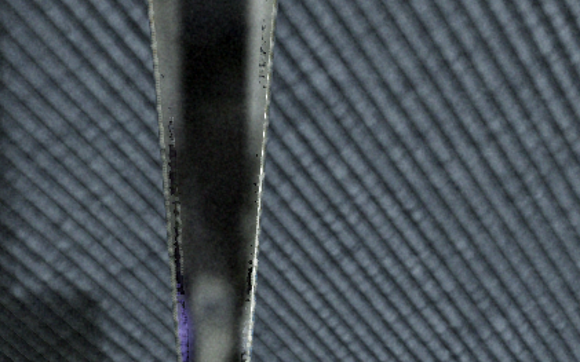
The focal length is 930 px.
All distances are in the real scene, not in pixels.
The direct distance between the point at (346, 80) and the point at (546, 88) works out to 2.8 cm.
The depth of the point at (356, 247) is 15.0 cm.
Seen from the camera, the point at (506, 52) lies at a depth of 13.4 cm.
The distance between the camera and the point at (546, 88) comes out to 13.7 cm.
